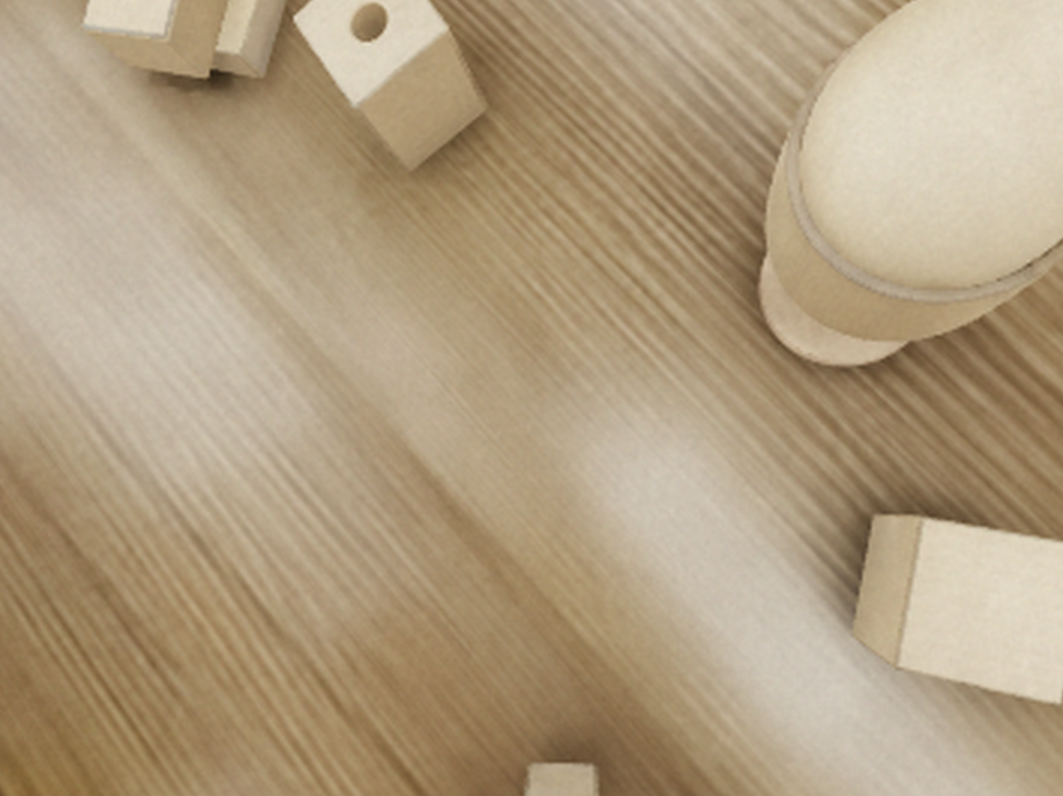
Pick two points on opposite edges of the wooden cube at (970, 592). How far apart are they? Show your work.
Physical span ≈ 3.0 cm
Opposite edges: (954, 681), (982, 527)
Span in the image = √((982 − 954)² + (681 − 527)²) = 157 px
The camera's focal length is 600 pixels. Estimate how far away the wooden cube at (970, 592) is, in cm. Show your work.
Distance = focal length × physical span ÷ span in the image = 600 × 3.0 ÷ 157 = 11.5 cm
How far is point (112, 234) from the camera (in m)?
0.193
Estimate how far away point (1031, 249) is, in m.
0.084
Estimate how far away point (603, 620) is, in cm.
15.8
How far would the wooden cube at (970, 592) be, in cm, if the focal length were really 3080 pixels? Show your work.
Distance = focal length × physical span ÷ span in the image = 3080 × 3.0 ÷ 157 = 58.9 cm
